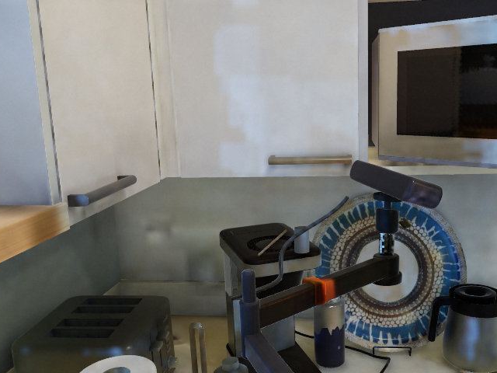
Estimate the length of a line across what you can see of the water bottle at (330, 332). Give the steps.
Real size ~ 7.6 cm
Opposite edges: (313, 332), (344, 332)
Size in the image = 344 - 313 = 31 px
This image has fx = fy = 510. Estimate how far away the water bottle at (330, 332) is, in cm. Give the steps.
Depth = focal length * real size / size in the image = 510 * 7.6 / 31 = 125.0 cm
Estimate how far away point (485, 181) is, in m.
1.413
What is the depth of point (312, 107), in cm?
106.1
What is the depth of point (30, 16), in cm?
66.3
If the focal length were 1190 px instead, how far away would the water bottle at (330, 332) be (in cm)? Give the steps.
Depth = focal length * real size / size in the image = 1190 * 7.6 / 31 = 291.7 cm
